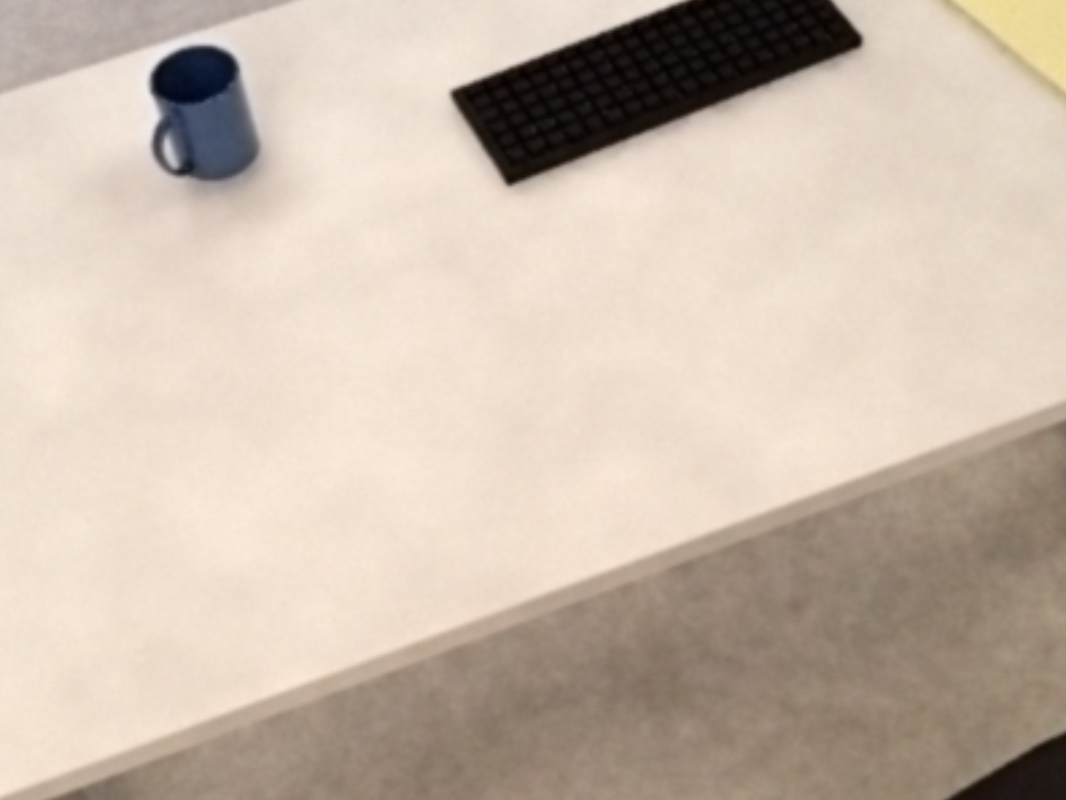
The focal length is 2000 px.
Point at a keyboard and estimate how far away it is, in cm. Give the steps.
Location: (722, 57)
Opposite edges: (476, 139), (830, 0)
Size in the image = sqrt((830 - 476)**2 + (139 - 0)**2) = 380 px
Real size ~ 35.7 cm
Distance from the camera = focal length * real size / size in the image = 2000 * 35.7 / 380 = 187.9 cm
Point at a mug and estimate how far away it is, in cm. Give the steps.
Location: (203, 146)
Opposite edges: (201, 45), (207, 183)
Size in the image = sqrt((207 - 201)**2 + (183 - 45)**2) = 138 px
Real size ~ 12.0 cm
Distance from the camera = focal length * real size / size in the image = 2000 * 12.0 / 138 = 173.9 cm
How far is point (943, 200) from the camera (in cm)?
172.3
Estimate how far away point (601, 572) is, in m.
1.528
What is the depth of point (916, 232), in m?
1.704
